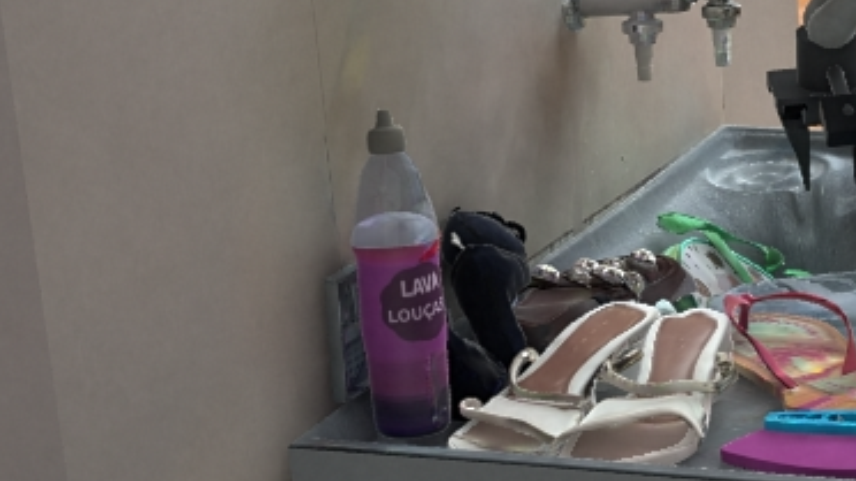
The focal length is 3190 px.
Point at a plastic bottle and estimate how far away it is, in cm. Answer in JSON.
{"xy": [408, 369], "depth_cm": 227.5}
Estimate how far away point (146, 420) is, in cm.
206.5
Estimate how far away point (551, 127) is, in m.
2.635
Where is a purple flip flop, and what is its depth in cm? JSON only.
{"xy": [829, 454], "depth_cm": 219.6}
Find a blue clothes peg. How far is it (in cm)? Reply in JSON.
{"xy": [836, 417], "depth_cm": 225.0}
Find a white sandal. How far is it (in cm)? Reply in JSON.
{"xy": [659, 429], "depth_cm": 225.2}
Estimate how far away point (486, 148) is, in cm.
252.2
